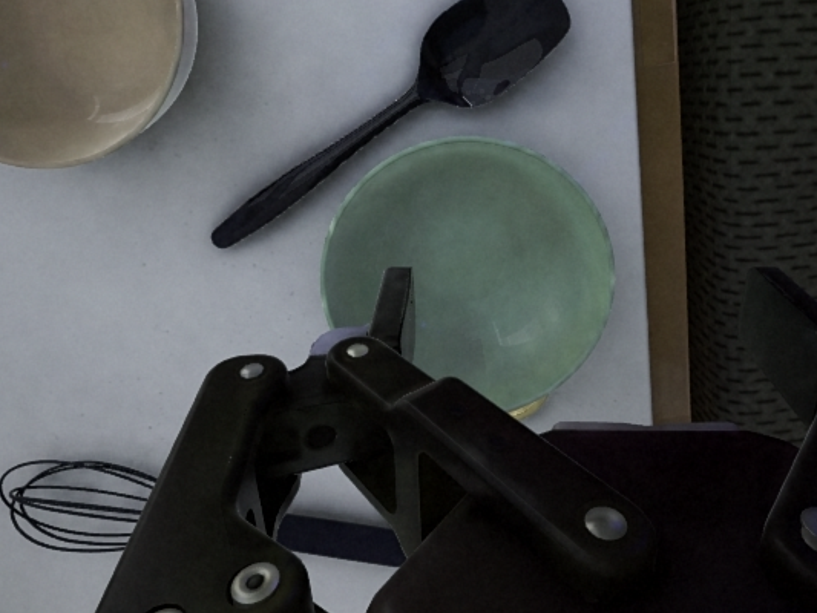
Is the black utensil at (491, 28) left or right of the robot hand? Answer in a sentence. Relative to my fingers, the black utensil at (491, 28) is on my left.
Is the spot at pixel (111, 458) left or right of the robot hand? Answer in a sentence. Relative to my fingers, the spot at pixel (111, 458) is on my left.
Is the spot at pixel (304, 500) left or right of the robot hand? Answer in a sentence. Relative to my fingers, the spot at pixel (304, 500) is on my left.
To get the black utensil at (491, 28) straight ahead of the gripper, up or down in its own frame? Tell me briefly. Shift up.
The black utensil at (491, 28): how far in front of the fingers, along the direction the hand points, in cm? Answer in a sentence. Only counting the approach direction, the black utensil at (491, 28) is forward of the fingertip plane by 19.6 centimetres.
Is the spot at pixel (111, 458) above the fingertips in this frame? No.
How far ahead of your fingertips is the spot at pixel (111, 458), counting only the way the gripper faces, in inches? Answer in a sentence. Measured along the approach axis, the fingertips are short of the spot at pixel (111, 458) by 6.5 inches.
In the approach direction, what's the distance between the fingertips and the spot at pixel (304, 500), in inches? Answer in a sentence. The gripper's remaining advance to be level with the spot at pixel (304, 500) is 6.3 inches.
